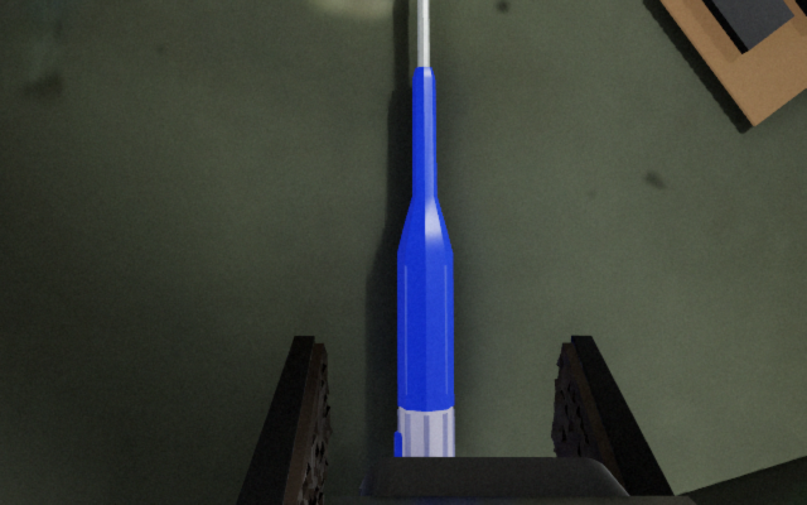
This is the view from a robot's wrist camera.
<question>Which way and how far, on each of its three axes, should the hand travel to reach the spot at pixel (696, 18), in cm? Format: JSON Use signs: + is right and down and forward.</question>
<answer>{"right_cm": 6.9, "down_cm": -6.3, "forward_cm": 7.8}</answer>
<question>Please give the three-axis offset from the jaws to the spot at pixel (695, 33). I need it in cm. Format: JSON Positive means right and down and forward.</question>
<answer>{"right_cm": 6.9, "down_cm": -5.9, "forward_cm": 7.6}</answer>
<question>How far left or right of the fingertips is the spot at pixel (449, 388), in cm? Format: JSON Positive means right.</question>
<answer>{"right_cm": 0.4}</answer>
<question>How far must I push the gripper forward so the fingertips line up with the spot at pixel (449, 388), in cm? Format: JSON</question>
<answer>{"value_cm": 3.2}</answer>
